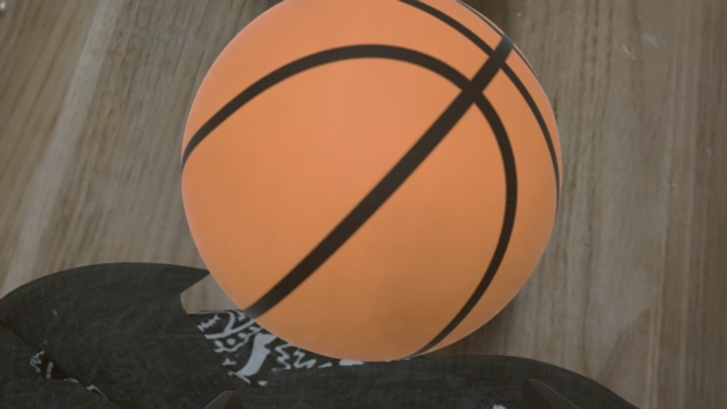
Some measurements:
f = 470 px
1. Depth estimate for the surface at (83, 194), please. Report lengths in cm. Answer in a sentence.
Measured from the camera, the surface at (83, 194) is 21.0 cm away.
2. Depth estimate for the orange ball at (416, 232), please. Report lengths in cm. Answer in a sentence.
Measured from the camera, the orange ball at (416, 232) is 9.9 cm away.
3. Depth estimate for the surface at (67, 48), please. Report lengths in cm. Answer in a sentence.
Measured from the camera, the surface at (67, 48) is 22.2 cm away.
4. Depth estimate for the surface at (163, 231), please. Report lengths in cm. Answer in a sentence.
Measured from the camera, the surface at (163, 231) is 20.8 cm away.
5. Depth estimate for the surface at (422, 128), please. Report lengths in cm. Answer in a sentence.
Measured from the camera, the surface at (422, 128) is 9.8 cm away.
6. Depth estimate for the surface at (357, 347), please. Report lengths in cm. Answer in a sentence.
Measured from the camera, the surface at (357, 347) is 11.9 cm away.
